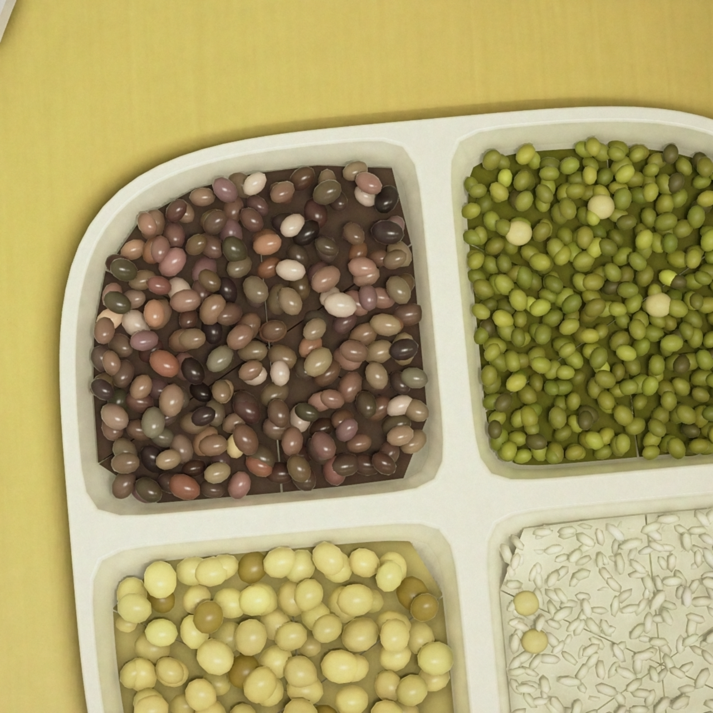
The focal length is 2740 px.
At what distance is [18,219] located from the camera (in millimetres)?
592

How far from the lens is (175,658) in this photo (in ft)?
1.888

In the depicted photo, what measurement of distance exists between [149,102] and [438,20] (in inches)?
2.57

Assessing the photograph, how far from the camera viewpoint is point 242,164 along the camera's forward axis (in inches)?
22.78

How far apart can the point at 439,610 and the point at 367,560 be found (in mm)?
19

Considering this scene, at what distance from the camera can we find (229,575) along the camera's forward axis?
1.887ft

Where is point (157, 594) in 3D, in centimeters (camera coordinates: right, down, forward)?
(-4.1, 4.9, 57.1)

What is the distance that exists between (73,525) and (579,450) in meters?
0.107

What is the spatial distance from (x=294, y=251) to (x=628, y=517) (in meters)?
0.090

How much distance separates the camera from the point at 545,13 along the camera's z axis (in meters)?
0.597

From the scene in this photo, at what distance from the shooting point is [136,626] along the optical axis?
1.890 feet

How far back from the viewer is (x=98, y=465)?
1.897ft

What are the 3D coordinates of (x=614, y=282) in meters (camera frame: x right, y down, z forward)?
(0.055, -0.016, 0.580)

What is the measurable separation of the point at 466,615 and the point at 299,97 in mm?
119

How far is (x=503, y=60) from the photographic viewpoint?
23.45 inches

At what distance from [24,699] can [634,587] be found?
0.131 meters

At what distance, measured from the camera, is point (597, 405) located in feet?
1.908

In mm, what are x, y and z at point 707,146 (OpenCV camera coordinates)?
(74, -44, 580)
